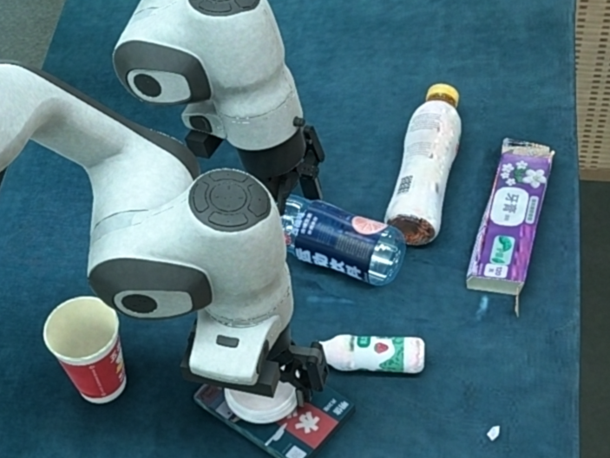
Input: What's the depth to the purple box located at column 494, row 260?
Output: The depth is 4.7 ft.
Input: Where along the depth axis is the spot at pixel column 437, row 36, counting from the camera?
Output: It's about 5.6 ft away.
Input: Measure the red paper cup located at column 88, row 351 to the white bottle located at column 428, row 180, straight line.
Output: Around 1.4 ft, point to point.
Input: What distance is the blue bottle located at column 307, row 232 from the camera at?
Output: It's 4.7 ft away.
